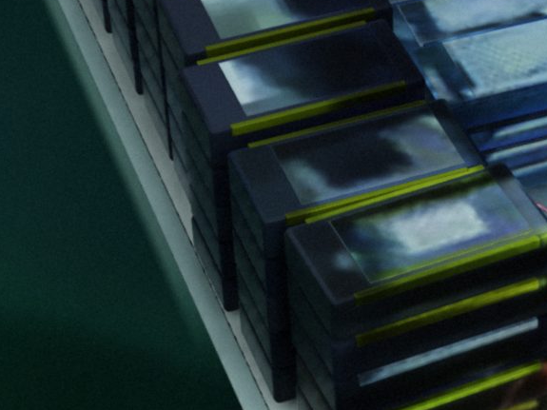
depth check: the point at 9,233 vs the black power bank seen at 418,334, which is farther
The point at 9,233
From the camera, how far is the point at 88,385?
1.3 m
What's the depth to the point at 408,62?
1.3 m
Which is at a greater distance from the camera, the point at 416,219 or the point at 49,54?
The point at 49,54
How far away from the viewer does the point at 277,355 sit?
1.3 m
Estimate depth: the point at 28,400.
1.3 m
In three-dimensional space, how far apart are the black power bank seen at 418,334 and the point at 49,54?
0.5 m
